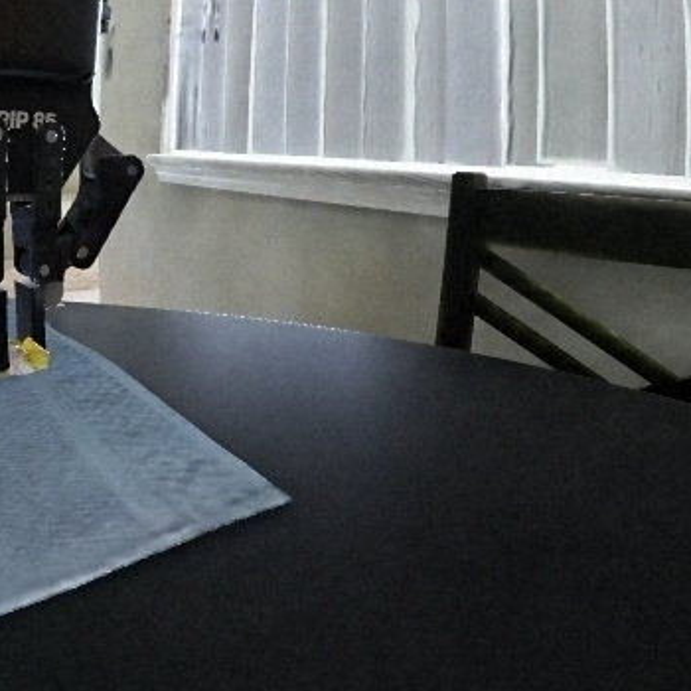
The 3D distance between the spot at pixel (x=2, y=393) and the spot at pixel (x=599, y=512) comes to 13.1 inches.
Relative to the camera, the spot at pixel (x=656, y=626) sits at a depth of 7.3 inches.
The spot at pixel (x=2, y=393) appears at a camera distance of 13.0 inches.
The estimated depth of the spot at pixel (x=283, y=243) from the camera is 34.6 inches.
